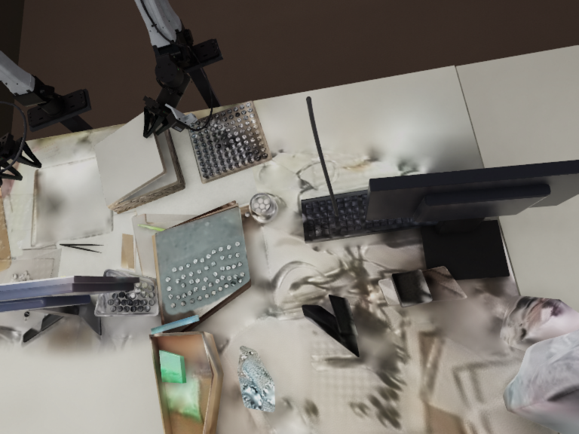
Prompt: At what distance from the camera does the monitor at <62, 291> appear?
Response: 822 millimeters

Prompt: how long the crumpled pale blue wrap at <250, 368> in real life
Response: 140 millimeters

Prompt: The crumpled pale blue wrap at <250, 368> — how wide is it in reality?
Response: 74 millimeters

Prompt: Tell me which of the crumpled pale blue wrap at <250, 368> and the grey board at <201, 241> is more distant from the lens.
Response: the grey board

